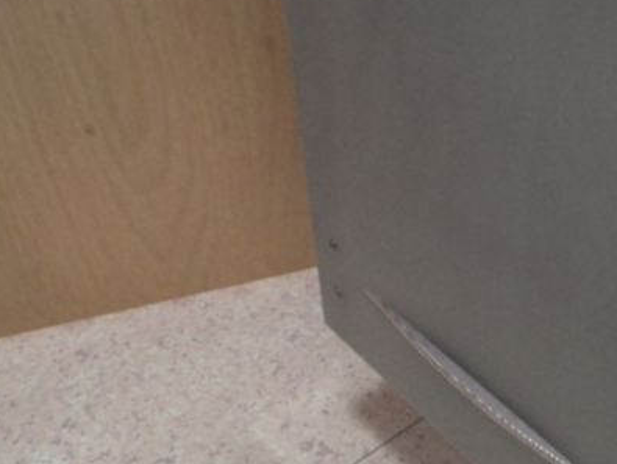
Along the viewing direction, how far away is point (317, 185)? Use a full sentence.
The distance from the camera to point (317, 185) comes out to 0.414 m.

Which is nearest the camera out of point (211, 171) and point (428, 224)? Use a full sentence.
Of point (211, 171) and point (428, 224), the camera is closer to point (428, 224).

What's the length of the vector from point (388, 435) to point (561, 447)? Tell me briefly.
The distance from point (388, 435) to point (561, 447) is 0.191 m.

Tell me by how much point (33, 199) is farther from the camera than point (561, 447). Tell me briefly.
The range offset of point (33, 199) beyond point (561, 447) is 0.210 m.

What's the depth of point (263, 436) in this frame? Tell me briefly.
The distance from the camera to point (263, 436) is 0.519 m.

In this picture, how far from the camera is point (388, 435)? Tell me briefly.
The distance from the camera to point (388, 435) is 0.510 m.

